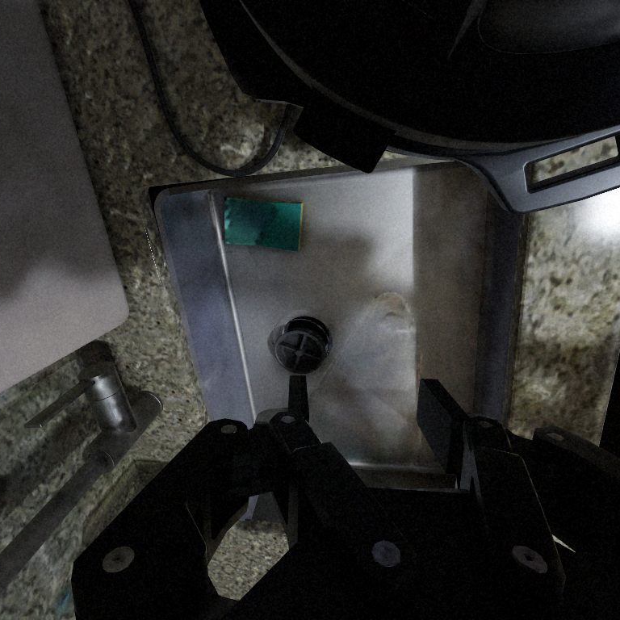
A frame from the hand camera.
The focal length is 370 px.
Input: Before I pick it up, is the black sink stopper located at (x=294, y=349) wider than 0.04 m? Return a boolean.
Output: true
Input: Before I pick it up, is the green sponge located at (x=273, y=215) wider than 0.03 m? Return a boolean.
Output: true
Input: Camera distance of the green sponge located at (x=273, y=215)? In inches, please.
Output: 20.4
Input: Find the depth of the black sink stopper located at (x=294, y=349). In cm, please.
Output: 59.8
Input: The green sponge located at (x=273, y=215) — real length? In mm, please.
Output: 114
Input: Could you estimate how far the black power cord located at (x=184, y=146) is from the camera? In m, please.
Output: 0.366
